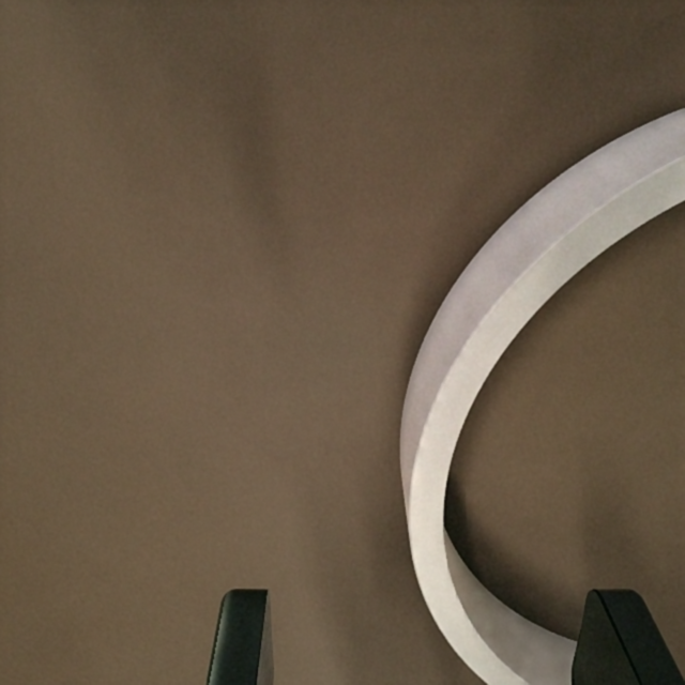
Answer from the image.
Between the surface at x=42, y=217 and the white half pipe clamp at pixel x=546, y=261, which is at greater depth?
the surface at x=42, y=217
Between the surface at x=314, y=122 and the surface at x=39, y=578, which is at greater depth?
the surface at x=39, y=578
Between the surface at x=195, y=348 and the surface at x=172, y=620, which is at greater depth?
the surface at x=172, y=620
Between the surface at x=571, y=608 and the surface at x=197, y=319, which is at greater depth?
the surface at x=571, y=608
